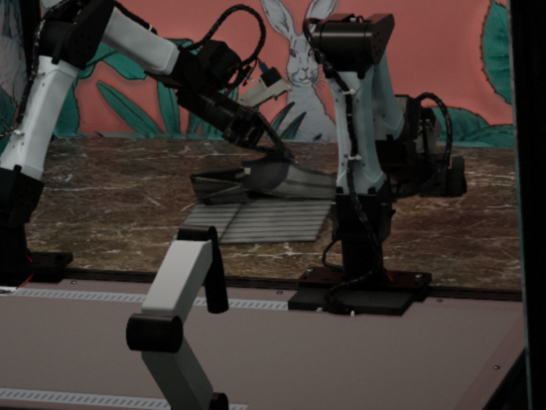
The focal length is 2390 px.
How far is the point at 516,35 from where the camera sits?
3.157 meters

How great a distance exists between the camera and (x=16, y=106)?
4.590 m

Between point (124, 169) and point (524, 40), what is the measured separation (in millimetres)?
1368

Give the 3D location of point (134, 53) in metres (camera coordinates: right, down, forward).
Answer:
(-0.230, -0.252, 3.958)

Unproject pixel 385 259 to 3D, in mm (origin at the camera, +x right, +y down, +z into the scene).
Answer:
(179, 87, 3796)

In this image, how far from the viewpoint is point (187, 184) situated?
167.88 inches

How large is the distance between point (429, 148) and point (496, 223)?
0.170 metres

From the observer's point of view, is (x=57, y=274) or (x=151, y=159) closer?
(x=57, y=274)

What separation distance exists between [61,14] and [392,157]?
608 millimetres

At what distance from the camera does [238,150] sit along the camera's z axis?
4436 millimetres

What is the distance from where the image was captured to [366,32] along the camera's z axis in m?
3.505

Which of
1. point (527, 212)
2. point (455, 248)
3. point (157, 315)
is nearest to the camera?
point (157, 315)

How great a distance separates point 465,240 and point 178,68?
0.575 metres

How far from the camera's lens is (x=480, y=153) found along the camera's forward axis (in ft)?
14.082

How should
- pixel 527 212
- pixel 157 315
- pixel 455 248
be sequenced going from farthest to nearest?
1. pixel 455 248
2. pixel 527 212
3. pixel 157 315

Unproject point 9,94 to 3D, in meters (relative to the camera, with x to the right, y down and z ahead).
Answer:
(-0.503, -0.210, 4.560)

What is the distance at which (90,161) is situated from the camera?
4.449 meters

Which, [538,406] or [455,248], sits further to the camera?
[455,248]

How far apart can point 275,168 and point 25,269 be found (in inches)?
19.99

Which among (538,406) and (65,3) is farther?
(65,3)

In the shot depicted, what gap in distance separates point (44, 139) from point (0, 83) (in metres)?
0.698

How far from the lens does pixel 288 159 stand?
4.070 meters

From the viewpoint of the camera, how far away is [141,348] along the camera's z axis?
9.525ft
